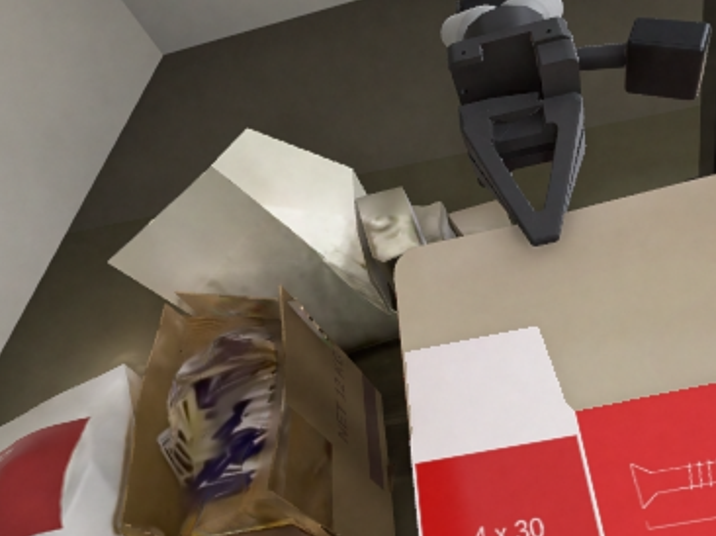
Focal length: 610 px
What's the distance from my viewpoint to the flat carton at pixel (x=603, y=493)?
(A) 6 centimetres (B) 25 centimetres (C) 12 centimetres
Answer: (B) 25 centimetres
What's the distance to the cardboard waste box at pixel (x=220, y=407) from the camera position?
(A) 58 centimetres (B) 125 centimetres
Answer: (B) 125 centimetres
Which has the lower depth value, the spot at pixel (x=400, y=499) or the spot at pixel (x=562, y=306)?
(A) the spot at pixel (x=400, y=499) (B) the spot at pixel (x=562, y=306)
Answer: (B) the spot at pixel (x=562, y=306)
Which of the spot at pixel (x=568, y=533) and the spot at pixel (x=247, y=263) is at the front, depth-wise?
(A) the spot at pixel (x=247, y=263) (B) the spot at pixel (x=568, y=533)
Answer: (B) the spot at pixel (x=568, y=533)
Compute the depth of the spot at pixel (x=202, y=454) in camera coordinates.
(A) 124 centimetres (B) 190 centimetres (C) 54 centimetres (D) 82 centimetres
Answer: (A) 124 centimetres
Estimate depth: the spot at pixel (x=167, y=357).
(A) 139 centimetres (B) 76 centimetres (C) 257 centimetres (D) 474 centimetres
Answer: (A) 139 centimetres
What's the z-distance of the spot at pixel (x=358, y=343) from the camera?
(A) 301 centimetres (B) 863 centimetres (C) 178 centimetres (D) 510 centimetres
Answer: (C) 178 centimetres
